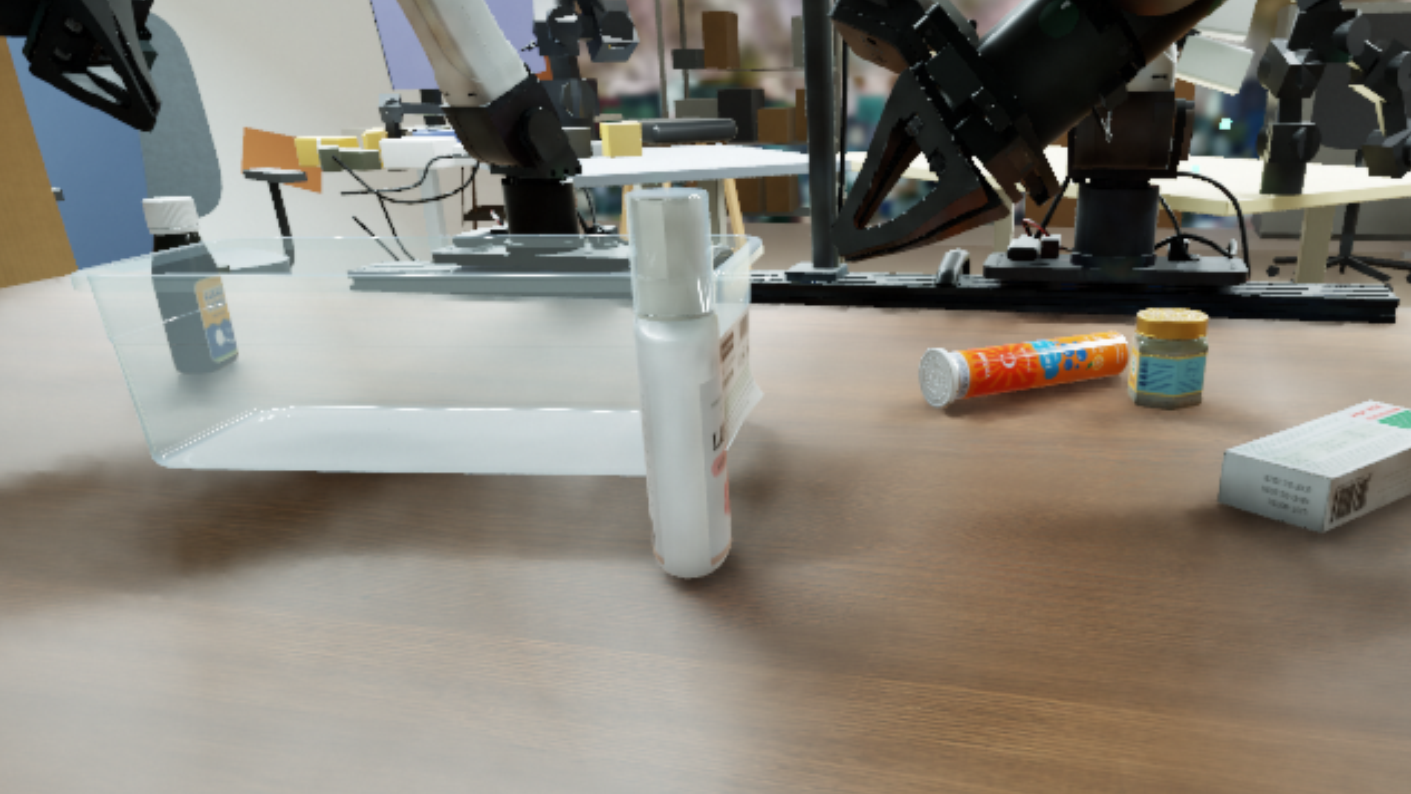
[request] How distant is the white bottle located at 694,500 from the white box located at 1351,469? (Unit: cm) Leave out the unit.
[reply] 27.2
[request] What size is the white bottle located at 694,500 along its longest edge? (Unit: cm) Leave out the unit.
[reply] 9.6
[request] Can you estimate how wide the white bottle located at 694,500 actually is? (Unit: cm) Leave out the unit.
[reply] 3.1
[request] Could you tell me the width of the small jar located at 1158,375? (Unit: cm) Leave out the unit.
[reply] 4.0
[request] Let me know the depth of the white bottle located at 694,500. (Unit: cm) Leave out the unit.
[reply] 41.3
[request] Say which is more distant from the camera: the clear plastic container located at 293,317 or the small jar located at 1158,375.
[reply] small jar
